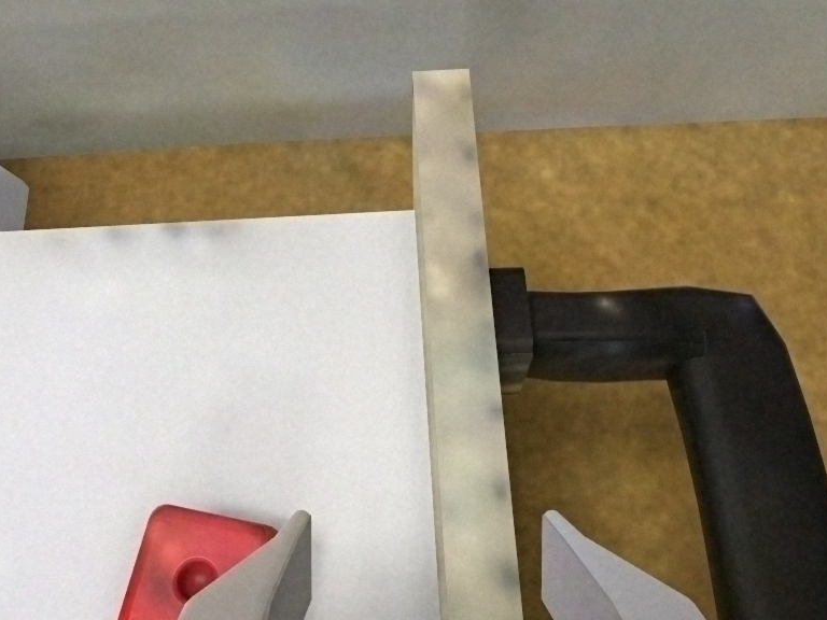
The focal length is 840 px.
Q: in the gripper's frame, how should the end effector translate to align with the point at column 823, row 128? It needs 21.2 centimeters right and 12.4 centimeters up.
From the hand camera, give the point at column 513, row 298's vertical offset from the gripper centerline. 4.6 centimeters up relative to the gripper axis.
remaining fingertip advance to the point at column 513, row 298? That'd be 6.2 centimeters.
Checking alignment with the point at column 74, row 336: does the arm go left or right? My answer: left.
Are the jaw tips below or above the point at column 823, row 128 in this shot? In the shot, the jaw tips are below the point at column 823, row 128.
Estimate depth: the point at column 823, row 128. Maybe 42.4 centimeters.
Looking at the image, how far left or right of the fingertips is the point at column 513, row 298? Just about 2.5 centimeters right.
